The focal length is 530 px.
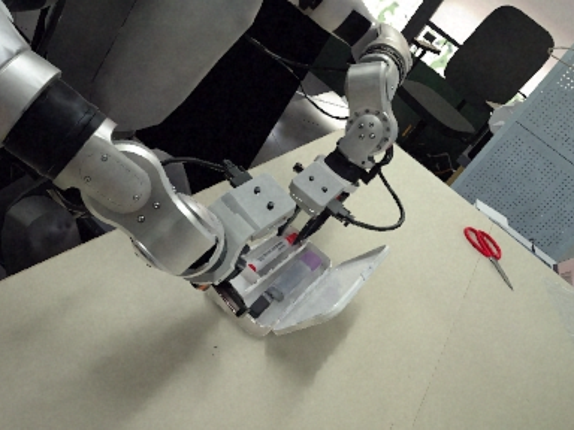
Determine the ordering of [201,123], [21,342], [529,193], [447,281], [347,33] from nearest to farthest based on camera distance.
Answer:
[21,342], [347,33], [447,281], [201,123], [529,193]

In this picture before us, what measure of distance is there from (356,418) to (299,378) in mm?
77

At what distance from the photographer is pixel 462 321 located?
847 millimetres

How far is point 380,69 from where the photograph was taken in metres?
0.605

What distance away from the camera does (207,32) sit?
57.9 cm

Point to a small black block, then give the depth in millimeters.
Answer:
[259,306], 605 millimeters

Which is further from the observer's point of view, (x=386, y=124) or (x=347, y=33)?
(x=347, y=33)

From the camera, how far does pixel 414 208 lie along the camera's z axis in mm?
1075

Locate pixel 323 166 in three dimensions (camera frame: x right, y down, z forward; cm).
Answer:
(4.4, -5.8, 63.8)

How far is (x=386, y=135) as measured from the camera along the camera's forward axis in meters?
0.617

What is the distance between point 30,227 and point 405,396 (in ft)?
1.628

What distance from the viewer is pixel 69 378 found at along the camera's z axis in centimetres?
45.2

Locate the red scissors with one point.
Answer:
(491, 257)

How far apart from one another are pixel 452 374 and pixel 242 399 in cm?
34.4

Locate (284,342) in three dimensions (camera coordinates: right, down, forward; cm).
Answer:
(-0.2, 14.7, 61.0)

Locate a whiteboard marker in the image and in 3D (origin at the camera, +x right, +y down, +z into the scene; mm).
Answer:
(259,260), at (-34, 57, 668)

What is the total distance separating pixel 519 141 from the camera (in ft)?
6.627

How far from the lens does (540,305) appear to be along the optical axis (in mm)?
1048

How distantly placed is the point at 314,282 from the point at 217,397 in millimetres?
223

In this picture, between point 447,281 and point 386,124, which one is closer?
point 386,124
